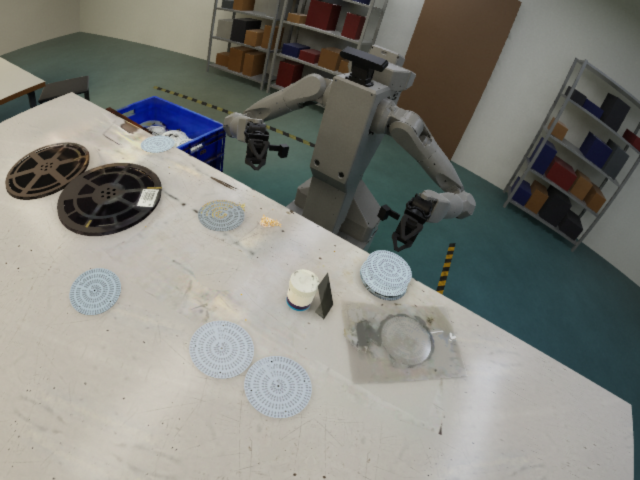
### Which of the round led board seen at (231,215) and the translucent stencil sheet seen at (385,328) is at the front, depth-wise?
The translucent stencil sheet is nearer.

### Need depth of the black chip reel seen at (102,213) from the camera.
Maybe 74.5 cm.

### How far does the spot at (185,358) lie from the point of view of this shot?
56.1 cm from the camera.

### Which of these two is further from the camera: the spot at (408,258), the spot at (427,170)?
The spot at (408,258).

